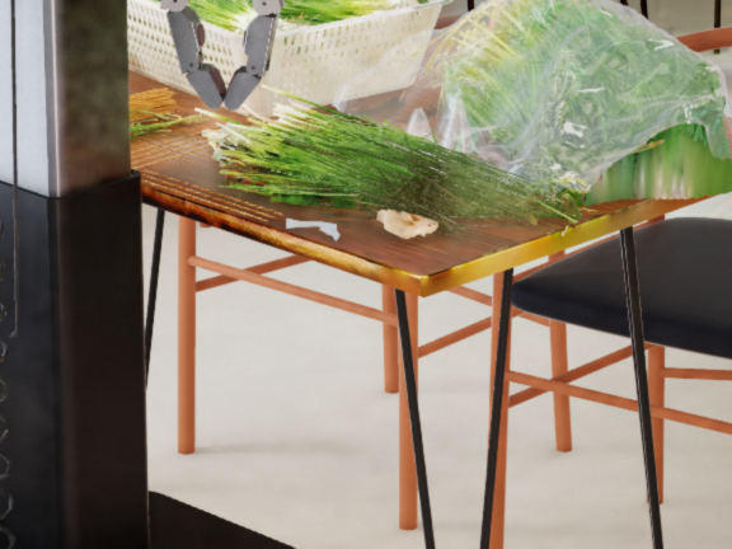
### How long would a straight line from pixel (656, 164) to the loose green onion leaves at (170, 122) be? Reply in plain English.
Estimated: 0.64 m.

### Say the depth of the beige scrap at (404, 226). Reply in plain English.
Looks like 4.17 m.

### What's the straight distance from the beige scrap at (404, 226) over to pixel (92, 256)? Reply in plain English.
I'd say 0.38 m.

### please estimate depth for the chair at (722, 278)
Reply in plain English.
Somewhere near 4.93 m.

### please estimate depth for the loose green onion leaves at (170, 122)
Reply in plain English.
Roughly 4.58 m from the viewpoint.

